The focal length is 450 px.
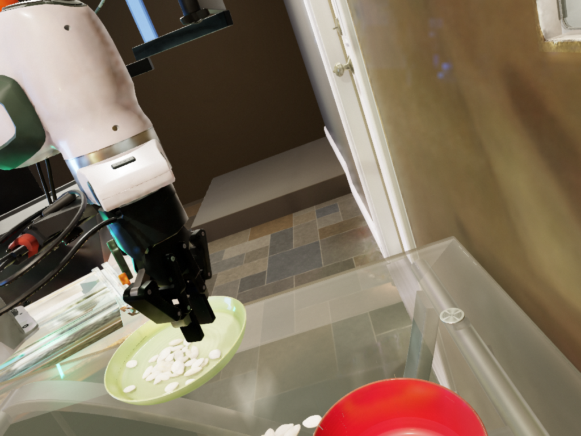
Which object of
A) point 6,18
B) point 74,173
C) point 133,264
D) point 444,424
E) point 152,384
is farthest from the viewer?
point 152,384

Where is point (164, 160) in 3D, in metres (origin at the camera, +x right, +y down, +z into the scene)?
(-0.108, -0.049, 0.386)

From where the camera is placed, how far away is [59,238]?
347 millimetres

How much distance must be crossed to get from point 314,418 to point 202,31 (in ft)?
2.268

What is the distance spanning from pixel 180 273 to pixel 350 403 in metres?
0.221

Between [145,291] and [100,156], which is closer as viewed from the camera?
[100,156]

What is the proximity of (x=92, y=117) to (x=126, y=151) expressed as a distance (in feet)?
0.128

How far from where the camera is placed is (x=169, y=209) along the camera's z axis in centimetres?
44.6

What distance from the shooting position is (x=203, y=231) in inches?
21.02

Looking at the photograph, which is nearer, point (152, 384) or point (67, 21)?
point (67, 21)

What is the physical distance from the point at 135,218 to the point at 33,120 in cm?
12.0

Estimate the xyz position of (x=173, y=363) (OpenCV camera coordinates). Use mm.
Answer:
(-140, 174, 542)

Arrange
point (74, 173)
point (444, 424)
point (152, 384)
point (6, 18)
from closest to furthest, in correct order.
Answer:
point (444, 424), point (6, 18), point (74, 173), point (152, 384)

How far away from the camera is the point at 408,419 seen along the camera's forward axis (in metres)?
0.354

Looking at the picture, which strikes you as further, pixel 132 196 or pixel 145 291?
pixel 145 291

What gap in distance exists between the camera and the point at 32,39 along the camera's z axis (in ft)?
1.201

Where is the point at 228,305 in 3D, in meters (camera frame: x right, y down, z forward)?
(-0.085, 0.120, 0.617)

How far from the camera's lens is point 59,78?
1.230 ft

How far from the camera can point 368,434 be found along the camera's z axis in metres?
0.357

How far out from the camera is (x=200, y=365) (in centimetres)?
52.3

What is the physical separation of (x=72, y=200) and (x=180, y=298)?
0.144 metres

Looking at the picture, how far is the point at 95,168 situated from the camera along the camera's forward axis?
0.396 metres

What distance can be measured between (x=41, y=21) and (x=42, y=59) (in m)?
0.030
